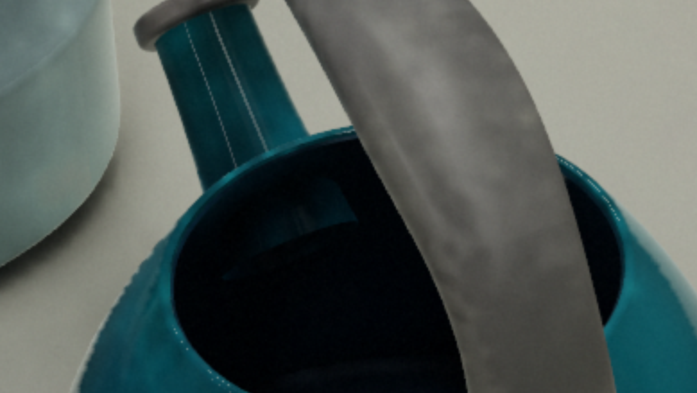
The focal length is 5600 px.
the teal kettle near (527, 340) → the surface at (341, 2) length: 6.1cm.
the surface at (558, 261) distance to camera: 83.3cm.
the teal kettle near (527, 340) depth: 83.2cm.
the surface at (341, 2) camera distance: 85.2cm.
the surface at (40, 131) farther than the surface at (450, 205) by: 16.6cm.
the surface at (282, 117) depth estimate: 93.4cm.
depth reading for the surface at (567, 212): 83.5cm.
